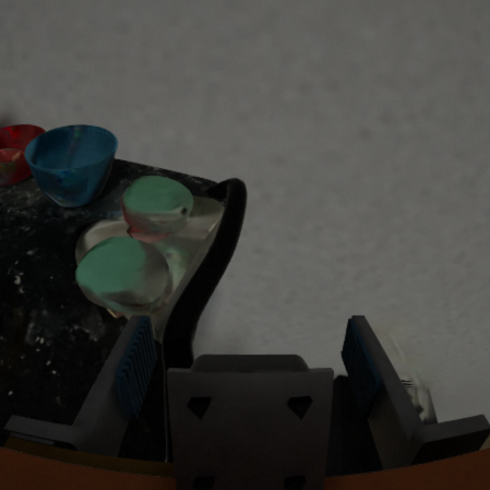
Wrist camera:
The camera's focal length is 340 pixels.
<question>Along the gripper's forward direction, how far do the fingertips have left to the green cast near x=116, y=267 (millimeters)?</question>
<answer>Looks like 91 mm.</answer>
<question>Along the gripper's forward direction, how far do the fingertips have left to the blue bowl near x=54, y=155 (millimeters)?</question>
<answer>Looks like 256 mm.</answer>
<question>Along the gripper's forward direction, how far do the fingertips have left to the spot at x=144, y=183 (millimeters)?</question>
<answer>Looks like 182 mm.</answer>
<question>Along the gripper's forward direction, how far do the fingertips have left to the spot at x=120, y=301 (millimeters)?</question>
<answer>Looks like 68 mm.</answer>
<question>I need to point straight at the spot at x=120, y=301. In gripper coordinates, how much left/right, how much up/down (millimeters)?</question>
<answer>To line the gripper up with the spot at x=120, y=301 in its own frame, it should move 87 mm to the left and 20 mm down.</answer>
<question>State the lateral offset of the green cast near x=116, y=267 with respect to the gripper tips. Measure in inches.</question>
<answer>Around 3.8 in to the left.</answer>
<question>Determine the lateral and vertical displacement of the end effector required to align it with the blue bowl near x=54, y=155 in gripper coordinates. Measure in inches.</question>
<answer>Move the gripper 9.3 in to the left and 2.9 in up.</answer>
